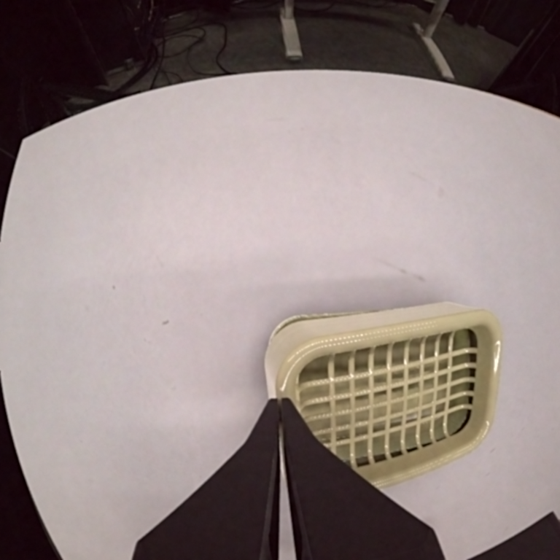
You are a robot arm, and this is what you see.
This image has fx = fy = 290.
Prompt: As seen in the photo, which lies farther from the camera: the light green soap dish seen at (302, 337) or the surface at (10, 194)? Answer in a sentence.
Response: Between the light green soap dish seen at (302, 337) and the surface at (10, 194), the one lying at greater depth is the surface at (10, 194).

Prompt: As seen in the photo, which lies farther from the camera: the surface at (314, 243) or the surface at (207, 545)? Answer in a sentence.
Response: Between the surface at (314, 243) and the surface at (207, 545), the one lying at greater depth is the surface at (314, 243).

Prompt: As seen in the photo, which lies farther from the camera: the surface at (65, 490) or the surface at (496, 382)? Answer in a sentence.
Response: Between the surface at (65, 490) and the surface at (496, 382), the one lying at greater depth is the surface at (65, 490).

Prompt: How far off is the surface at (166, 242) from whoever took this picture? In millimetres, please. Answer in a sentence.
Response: The distance from the camera to the surface at (166, 242) is 172 mm.

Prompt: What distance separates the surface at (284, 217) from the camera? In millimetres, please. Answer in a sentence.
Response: The range from the camera to the surface at (284, 217) is 176 mm.

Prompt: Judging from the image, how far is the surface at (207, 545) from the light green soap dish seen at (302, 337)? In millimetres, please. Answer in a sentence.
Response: distance from the surface at (207, 545) to the light green soap dish seen at (302, 337) is roughly 88 mm

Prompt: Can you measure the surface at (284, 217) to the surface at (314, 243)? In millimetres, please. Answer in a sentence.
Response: Between the surface at (284, 217) and the surface at (314, 243), the distance is 25 mm.

